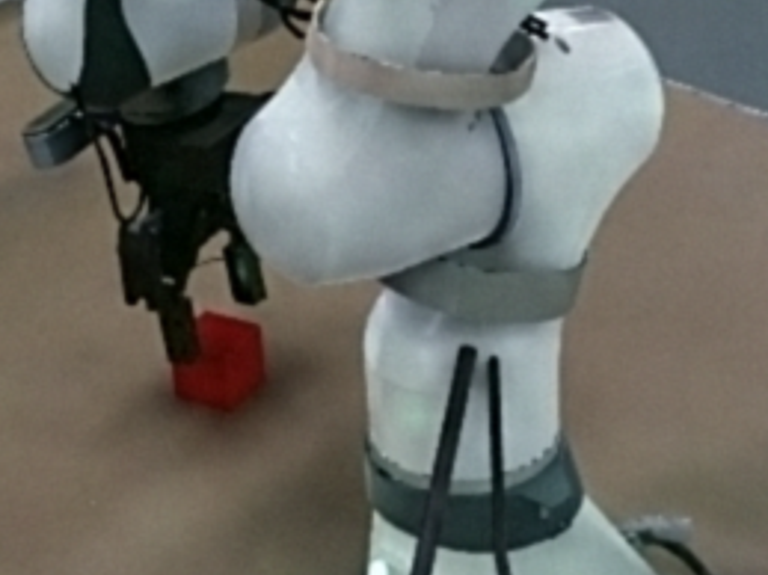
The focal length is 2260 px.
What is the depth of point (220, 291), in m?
1.780
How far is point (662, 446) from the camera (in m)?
1.565
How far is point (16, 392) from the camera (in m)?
1.684
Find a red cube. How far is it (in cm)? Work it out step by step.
Location: (229, 357)
Opposite edges: (210, 405), (232, 317)
Size in the image = sqrt((232 - 210)^2 + (405 - 317)^2) = 91 px
Actual size ≈ 6.7 cm
Depth = focal length * actual size / size in the image = 2260 * 6.7 / 91 = 166.4 cm
